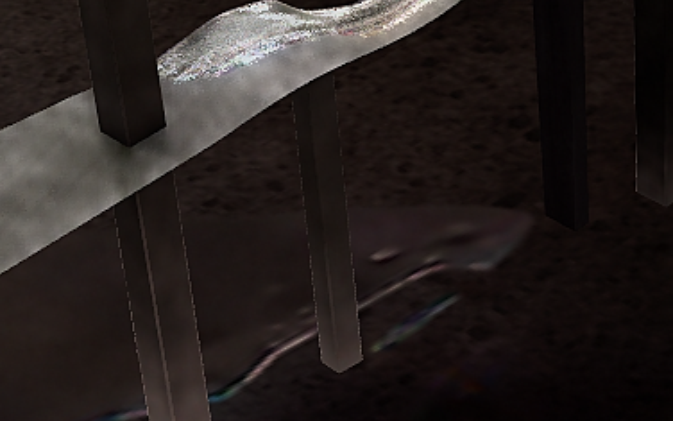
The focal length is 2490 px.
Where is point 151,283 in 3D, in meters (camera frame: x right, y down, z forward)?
(-0.154, 0.061, 2.073)

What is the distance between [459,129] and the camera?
2.60m

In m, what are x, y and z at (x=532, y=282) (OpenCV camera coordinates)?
(0.187, 0.068, 2.387)

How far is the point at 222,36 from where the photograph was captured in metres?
2.10

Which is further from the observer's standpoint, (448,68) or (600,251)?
(448,68)

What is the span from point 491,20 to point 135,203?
32.89 inches

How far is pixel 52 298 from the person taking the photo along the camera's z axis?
238.5 centimetres

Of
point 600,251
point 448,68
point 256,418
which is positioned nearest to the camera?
point 256,418

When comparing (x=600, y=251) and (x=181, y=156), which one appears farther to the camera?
(x=600, y=251)

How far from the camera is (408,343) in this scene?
91.22 inches

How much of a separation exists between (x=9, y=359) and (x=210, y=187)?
33.9 cm

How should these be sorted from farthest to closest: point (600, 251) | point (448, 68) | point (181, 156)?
point (448, 68)
point (600, 251)
point (181, 156)

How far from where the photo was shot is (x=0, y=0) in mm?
2877

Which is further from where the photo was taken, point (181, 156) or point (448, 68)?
point (448, 68)

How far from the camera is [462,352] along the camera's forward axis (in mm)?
2303

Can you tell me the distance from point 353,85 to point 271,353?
46.9cm

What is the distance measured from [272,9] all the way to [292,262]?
36.2 cm

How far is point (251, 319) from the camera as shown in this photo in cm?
235.3

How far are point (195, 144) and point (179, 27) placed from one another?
83.6 cm

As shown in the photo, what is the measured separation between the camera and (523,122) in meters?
2.60

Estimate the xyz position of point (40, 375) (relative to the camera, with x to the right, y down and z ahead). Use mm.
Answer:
(-271, 151, 2280)

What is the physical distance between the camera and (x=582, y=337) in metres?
2.31

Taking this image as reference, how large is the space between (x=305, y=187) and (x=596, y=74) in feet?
1.94
